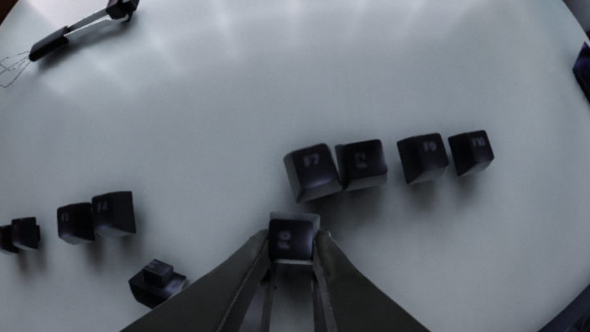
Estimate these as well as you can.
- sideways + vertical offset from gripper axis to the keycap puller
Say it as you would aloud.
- Left by fifteen centimetres; up by ten centimetres
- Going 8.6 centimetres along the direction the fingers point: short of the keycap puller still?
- No
